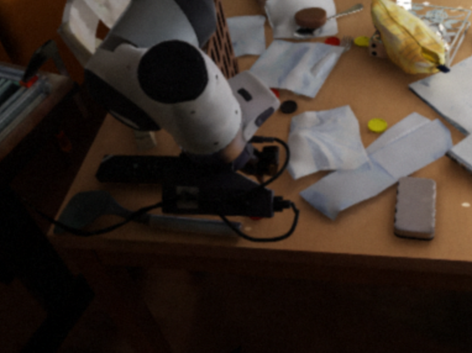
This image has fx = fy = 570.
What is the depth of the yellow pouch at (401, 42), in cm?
103.9
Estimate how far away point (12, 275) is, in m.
1.400
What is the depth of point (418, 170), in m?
0.926
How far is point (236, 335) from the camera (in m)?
1.568
